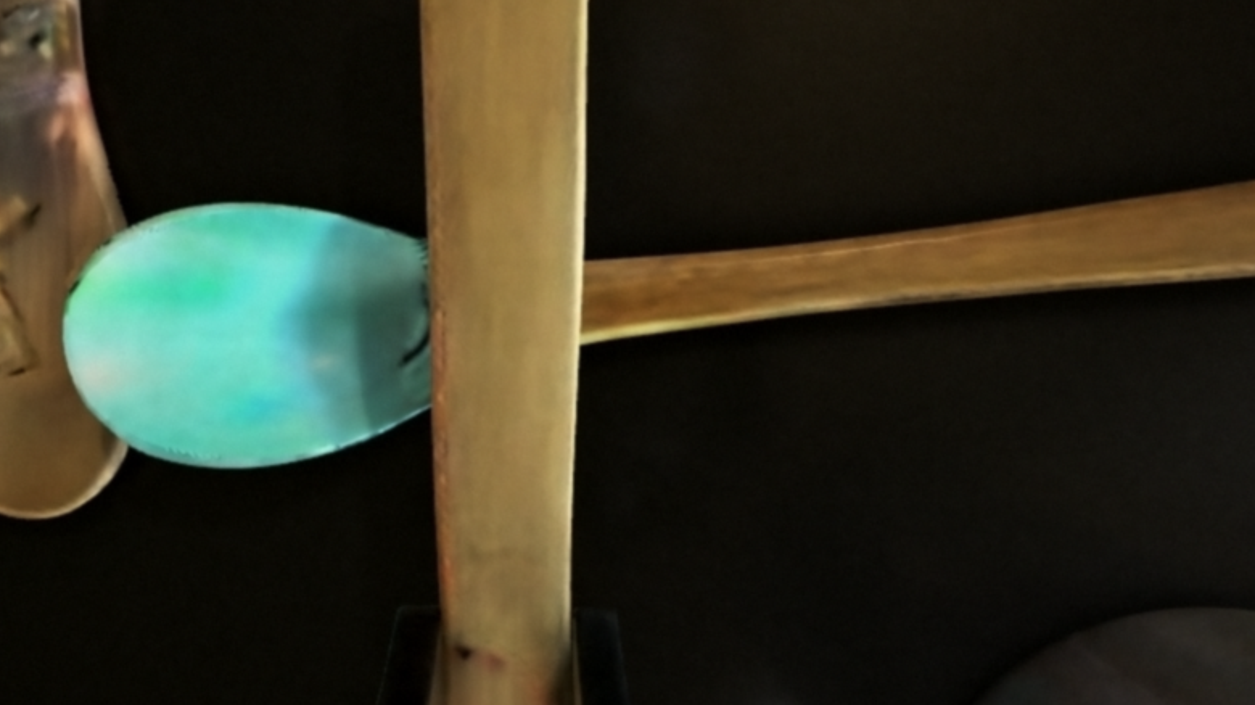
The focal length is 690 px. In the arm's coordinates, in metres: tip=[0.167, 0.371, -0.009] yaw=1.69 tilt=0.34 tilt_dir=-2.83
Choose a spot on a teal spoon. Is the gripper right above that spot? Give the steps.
Teal spoon: at (148, 321)
Going straight down, the gripper lands at: (529, 538)
Error right in the picture ≈ -0.081 m
Error up in the picture ≈ 0.056 m
Picture right, in the arm's axes = (cos(yaw), sin(yaw)) = (cos(1.69), sin(1.69)) = (-0.119, 0.993)
Picture up, in the arm's axes = (-sin(yaw), cos(yaw)) = (-0.993, -0.119)
Move = error right × picture right + error up × picture up = -0.081 × (-0.119, 0.993) + 0.056 × (-0.993, -0.119) = (-0.046, -0.087) m
Goal = tip + move = (0.167, 0.371) + (-0.046, -0.087) = (0.121, 0.284) m
Distance to move = √((-0.046)² + (-0.087)²) = 0.098 m
Lined up (within 0.02 m)? 0.098 ≥ 0.02, so no
